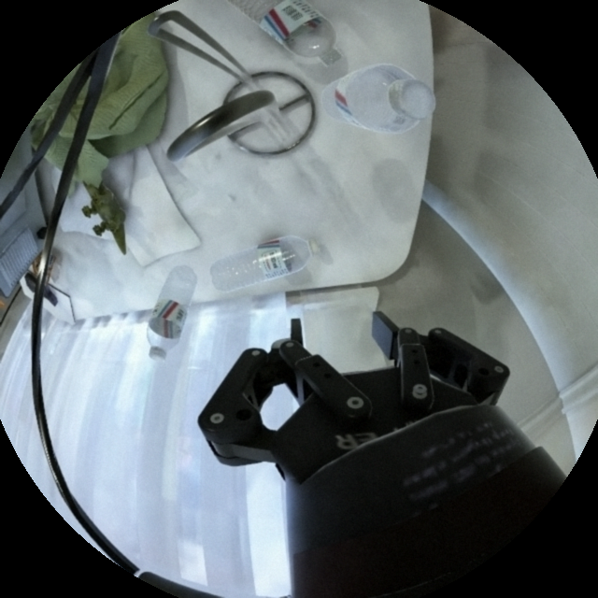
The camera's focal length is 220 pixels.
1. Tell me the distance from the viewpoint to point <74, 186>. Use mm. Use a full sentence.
Point <74, 186> lies at roughly 211 millimetres from the camera.
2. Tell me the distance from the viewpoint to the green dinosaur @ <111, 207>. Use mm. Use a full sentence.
The green dinosaur @ <111, 207> lies at roughly 252 millimetres from the camera.
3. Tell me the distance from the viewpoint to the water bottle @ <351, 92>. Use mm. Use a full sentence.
The water bottle @ <351, 92> lies at roughly 110 millimetres from the camera.
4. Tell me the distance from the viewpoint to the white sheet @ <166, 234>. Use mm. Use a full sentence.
The white sheet @ <166, 234> lies at roughly 342 millimetres from the camera.
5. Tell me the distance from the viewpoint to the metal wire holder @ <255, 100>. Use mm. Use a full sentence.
The metal wire holder @ <255, 100> lies at roughly 36 millimetres from the camera.
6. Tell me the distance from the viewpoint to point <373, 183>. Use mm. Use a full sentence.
Point <373, 183> lies at roughly 308 millimetres from the camera.
